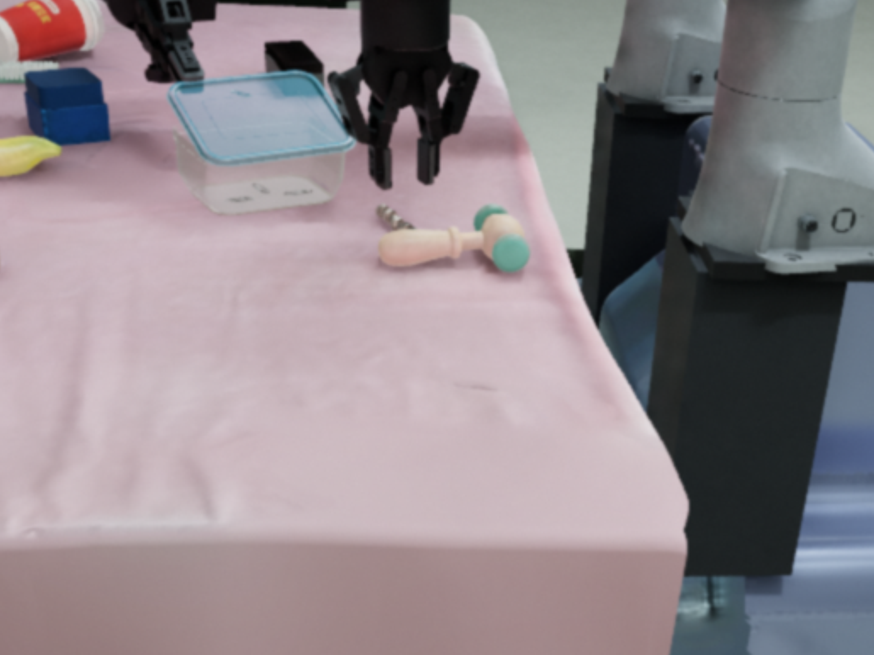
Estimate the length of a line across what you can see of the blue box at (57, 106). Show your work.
Actual span: about 8.0 cm
Opposite edges: (27, 109), (104, 103)
Apparent span = sqrt((104 - 27)^2 + (109 - 103)^2) = 77 px
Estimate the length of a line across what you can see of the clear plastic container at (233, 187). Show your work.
Actual span: about 14.4 cm
Opposite edges: (178, 166), (335, 192)
Apparent span = sqrt((335 - 178)^2 + (192 - 166)^2) = 159 px
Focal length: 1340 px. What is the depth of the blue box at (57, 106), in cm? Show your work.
Depth = focal length * actual span / apparent span = 1340 * 8.0 / 77 = 139.2 cm
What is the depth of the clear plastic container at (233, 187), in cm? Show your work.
Depth = focal length * actual span / apparent span = 1340 * 14.4 / 159 = 121.4 cm
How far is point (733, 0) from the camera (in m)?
1.135
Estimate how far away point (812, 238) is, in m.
1.199
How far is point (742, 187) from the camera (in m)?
1.180
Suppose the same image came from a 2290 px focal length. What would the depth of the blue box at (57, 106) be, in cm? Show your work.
Depth = focal length * actual span / apparent span = 2290 * 8.0 / 77 = 237.9 cm
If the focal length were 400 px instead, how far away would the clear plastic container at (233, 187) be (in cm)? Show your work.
Depth = focal length * actual span / apparent span = 400 * 14.4 / 159 = 36.2 cm
